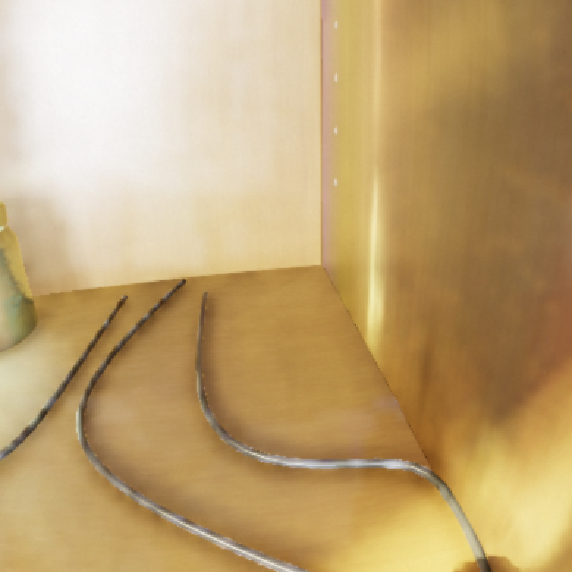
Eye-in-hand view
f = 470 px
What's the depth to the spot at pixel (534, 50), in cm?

about 8 cm

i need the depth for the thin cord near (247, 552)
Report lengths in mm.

about 127 mm

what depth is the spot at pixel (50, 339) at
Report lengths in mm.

about 260 mm

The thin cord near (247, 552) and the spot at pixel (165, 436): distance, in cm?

about 7 cm

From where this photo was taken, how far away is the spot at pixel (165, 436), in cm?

about 18 cm

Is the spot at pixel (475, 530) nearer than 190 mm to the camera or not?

yes

